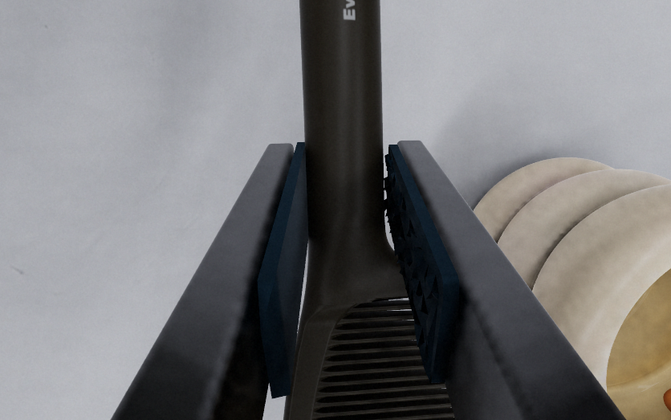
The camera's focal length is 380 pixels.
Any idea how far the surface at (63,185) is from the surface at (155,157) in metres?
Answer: 0.043
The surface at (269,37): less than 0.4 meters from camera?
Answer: Yes.
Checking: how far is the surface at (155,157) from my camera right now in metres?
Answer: 0.182
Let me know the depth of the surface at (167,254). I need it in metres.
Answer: 0.196
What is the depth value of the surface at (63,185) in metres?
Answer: 0.182
